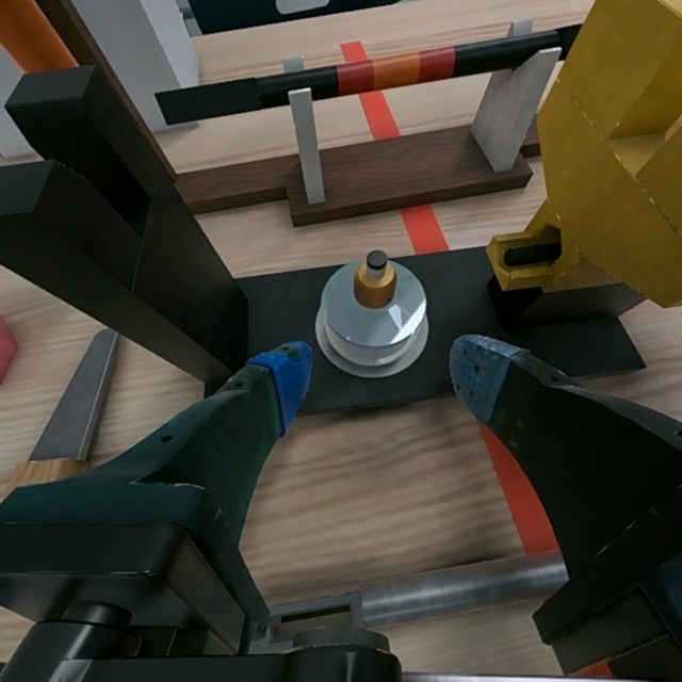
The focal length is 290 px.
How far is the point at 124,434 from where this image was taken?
0.136m

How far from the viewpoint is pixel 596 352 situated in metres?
0.129

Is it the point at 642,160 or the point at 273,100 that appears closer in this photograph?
the point at 642,160

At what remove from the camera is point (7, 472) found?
0.132 meters

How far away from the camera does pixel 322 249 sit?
0.574ft

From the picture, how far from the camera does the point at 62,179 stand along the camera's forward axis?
5.1 cm

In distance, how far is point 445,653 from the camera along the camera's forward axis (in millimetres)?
100

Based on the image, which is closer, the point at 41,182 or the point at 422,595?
the point at 41,182

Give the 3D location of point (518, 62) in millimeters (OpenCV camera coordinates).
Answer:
(87, -136, 143)

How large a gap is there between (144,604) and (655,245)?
0.119 meters

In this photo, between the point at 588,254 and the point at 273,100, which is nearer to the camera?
the point at 588,254

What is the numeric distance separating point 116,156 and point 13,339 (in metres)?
0.163

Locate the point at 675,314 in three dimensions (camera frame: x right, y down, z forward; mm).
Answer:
(167, -13, 146)

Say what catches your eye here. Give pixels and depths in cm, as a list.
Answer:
- burner [364,318]: 11.2 cm
- banded rod [172,110]: 13.6 cm

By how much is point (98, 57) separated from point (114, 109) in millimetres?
120

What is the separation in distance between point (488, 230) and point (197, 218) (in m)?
0.183

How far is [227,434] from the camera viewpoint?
0.070 metres

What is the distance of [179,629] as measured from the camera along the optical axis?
0.045 m
